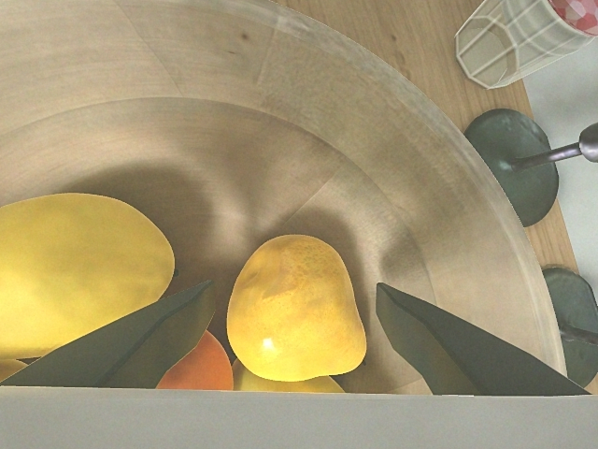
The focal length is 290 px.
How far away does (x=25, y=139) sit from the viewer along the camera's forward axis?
12.3 cm

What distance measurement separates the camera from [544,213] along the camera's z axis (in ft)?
0.915

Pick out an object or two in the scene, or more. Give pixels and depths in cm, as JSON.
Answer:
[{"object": "yellow fruit", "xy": [302, 325], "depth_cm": 12.2}]

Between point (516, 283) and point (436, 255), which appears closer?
point (516, 283)

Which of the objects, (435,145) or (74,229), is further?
(435,145)

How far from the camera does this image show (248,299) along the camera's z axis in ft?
0.438

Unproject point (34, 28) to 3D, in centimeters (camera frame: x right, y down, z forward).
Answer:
(-9.2, -6.8, 10.0)

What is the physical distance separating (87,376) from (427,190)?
148 mm

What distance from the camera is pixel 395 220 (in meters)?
0.161

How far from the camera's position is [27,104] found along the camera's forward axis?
0.115 meters

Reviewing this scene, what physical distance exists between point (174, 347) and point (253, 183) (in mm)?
98

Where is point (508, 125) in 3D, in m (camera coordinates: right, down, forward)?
(0.203, -0.095, 0.278)

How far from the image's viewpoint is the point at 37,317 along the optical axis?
3.95 inches

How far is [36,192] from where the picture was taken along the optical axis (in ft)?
0.445

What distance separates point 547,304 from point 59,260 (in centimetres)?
20.1

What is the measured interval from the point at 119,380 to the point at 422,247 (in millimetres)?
145

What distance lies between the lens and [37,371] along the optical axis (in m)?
0.068

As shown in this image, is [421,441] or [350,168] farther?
[350,168]
